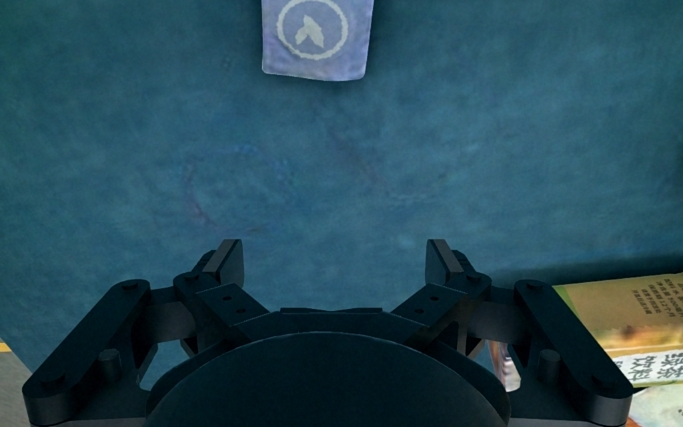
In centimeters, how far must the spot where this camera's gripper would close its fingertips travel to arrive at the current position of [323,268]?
13.8

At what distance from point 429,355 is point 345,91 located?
18.2cm

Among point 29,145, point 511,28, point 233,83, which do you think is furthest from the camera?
point 29,145

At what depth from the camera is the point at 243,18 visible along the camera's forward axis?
24.2 centimetres

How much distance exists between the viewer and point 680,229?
310 millimetres

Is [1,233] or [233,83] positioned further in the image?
[1,233]

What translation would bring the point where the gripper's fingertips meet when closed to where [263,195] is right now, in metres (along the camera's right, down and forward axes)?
(-0.049, -0.031, 0.101)

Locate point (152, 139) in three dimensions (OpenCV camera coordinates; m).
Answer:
(-0.117, -0.046, 0.286)

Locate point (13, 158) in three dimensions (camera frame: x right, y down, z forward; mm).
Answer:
(-211, -35, 297)

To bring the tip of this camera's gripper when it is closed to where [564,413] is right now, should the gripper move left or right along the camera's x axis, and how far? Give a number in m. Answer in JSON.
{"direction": "right", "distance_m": 0.054}

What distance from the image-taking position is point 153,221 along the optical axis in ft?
1.060

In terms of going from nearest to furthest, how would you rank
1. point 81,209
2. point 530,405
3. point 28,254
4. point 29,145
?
point 530,405 → point 29,145 → point 81,209 → point 28,254

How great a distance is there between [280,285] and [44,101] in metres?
0.194

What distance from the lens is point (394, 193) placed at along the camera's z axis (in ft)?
0.991

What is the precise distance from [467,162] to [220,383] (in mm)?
244

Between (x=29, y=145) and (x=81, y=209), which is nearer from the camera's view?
(x=29, y=145)

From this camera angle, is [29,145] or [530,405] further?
[29,145]

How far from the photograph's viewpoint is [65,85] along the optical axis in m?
0.267

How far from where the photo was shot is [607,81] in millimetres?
254

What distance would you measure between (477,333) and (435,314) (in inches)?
1.59

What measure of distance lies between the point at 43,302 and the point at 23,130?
160mm

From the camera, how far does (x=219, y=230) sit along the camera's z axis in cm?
32.5

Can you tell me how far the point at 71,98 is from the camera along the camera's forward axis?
272 millimetres

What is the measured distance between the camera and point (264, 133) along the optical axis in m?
0.280

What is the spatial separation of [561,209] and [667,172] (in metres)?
0.064

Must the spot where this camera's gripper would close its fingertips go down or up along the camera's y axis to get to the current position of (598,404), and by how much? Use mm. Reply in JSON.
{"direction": "down", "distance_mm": 23}

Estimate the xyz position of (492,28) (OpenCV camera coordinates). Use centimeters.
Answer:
(7.8, -9.6, 24.0)
